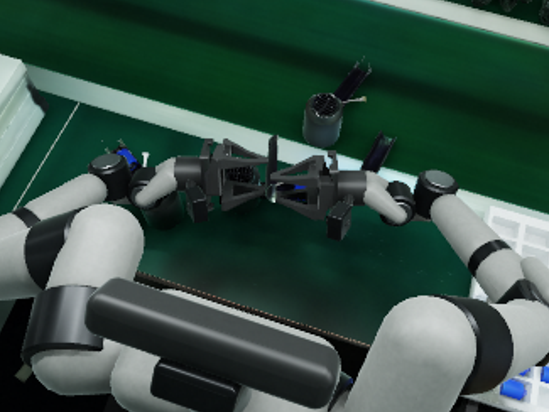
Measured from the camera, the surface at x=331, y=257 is 1123 millimetres away.
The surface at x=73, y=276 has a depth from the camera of 597 millimetres.
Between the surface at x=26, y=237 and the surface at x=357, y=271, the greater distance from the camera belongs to the surface at x=357, y=271.
